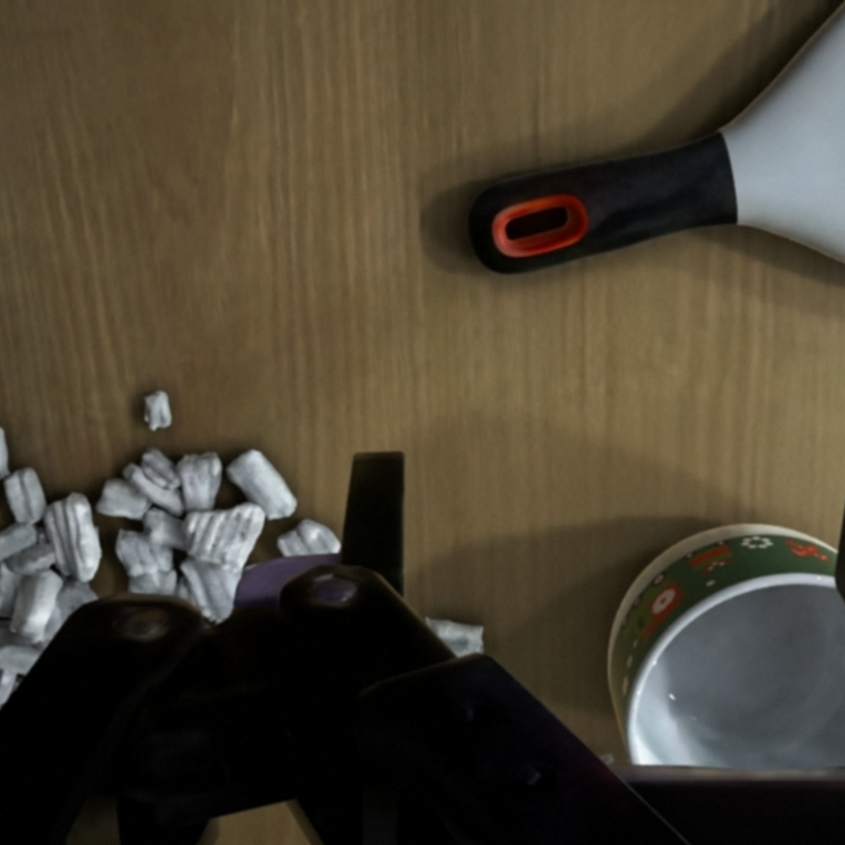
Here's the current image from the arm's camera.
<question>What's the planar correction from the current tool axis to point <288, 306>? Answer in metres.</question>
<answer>It's 0.082 m left and 0.065 m down.</answer>
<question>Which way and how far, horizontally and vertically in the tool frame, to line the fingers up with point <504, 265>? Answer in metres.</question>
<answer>Go 0.006 m right and 0.043 m down.</answer>
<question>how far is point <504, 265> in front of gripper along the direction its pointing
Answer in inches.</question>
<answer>Looks like 11.7 in.</answer>
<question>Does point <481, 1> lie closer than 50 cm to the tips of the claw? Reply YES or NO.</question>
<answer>YES.</answer>
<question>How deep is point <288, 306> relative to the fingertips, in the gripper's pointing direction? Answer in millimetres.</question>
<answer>Estimated 317 mm.</answer>
